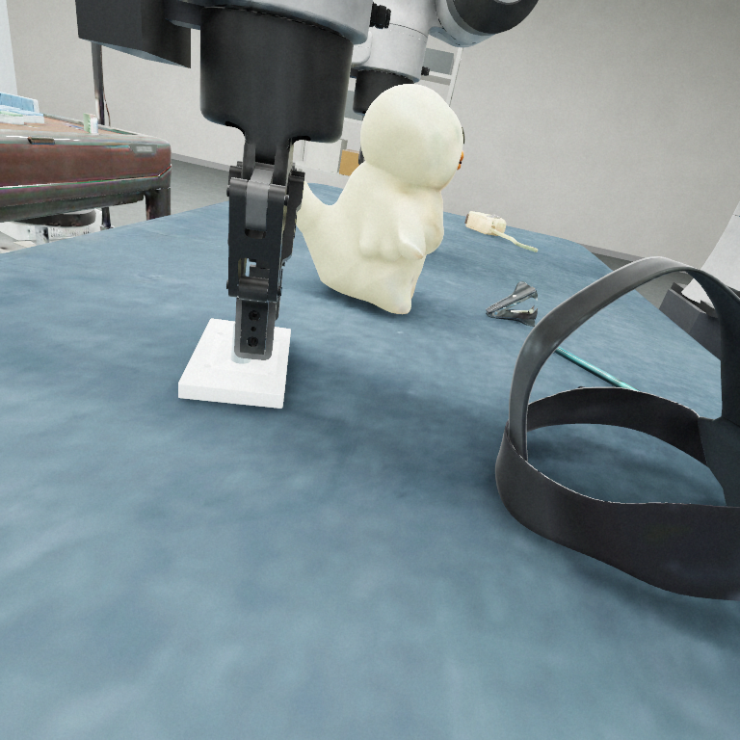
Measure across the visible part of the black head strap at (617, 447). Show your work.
Physical size ≈ 13.0 cm
Opposite edges: (617, 269), (617, 568)
Apparent size = 568 − 269 = 299 px
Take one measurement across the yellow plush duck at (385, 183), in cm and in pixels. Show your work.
Physical size ≈ 19.2 cm
Opposite edges: (336, 290), (429, 88)
Apparent size = √((429 − 336)² + (290 − 88)²) = 222 px
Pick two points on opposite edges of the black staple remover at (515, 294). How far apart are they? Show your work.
Physical size ≈ 4.3 cm
Opposite edges: (510, 319), (518, 282)
Apparent size = √((518 − 510)² + (319 − 282)²) = 38 px
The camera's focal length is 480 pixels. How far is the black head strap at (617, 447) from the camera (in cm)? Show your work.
Depth = focal length × physical size ÷ apparent size = 480 × 13.0 ÷ 299 = 20.9 cm
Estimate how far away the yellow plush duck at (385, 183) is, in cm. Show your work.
Depth = focal length × physical size ÷ apparent size = 480 × 19.2 ÷ 222 = 41.5 cm
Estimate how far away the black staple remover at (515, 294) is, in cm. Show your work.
Depth = focal length × physical size ÷ apparent size = 480 × 4.3 ÷ 38 = 54.3 cm
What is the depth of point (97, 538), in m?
0.184
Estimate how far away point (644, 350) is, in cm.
52.6
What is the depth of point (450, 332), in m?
0.459
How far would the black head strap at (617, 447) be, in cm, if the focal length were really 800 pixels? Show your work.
Depth = focal length × physical size ÷ apparent size = 800 × 13.0 ÷ 299 = 34.8 cm
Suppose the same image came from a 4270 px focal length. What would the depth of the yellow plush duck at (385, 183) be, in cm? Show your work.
Depth = focal length × physical size ÷ apparent size = 4270 × 19.2 ÷ 222 = 369.3 cm
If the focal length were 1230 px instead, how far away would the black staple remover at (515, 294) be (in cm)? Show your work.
Depth = focal length × physical size ÷ apparent size = 1230 × 4.3 ÷ 38 = 139.2 cm
